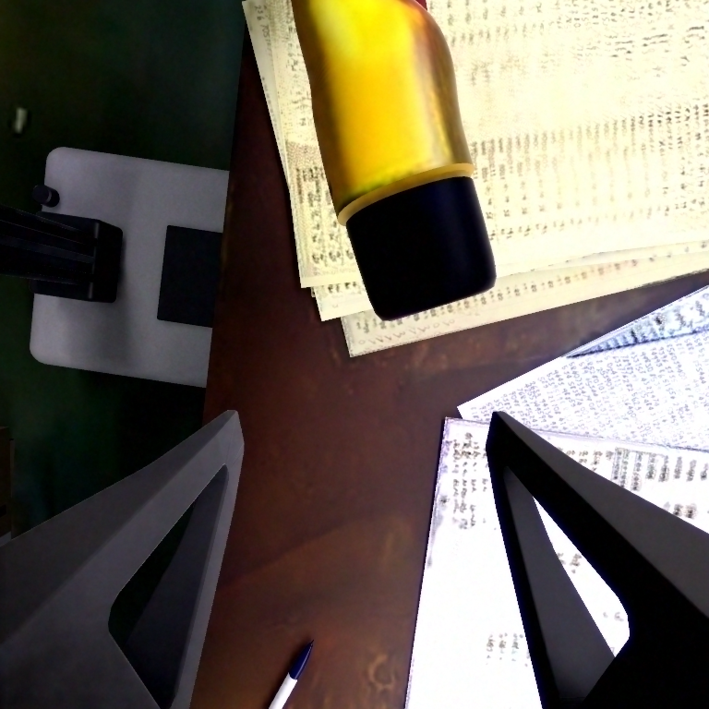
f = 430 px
Input: Does pixel x=30, y=90 or the white pen at x=301, y=663 sit farther from the camera?
Output: pixel x=30, y=90
Input: Please report the distance between the lens and the cream form sheet at x=255, y=18.
Output: approximately 10.2in
Input: Compared to pixel x=239, y=227, how much farther from the lens is pixel x=31, y=231?
Output: approximately 16.0in
Input: Distance, the cream form sheet at x=255, y=18 to the white pen at x=301, y=663?
Output: approximately 16.1in
Input: How far off is pixel x=462, y=362 from whoever took this picture?
Output: approximately 10.9in
